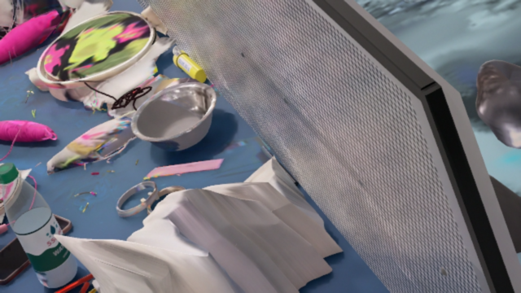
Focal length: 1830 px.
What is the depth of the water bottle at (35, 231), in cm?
287.6
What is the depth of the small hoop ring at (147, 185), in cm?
303.7
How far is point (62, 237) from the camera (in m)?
2.723
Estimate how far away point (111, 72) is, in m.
3.373
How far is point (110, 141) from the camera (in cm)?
321.1
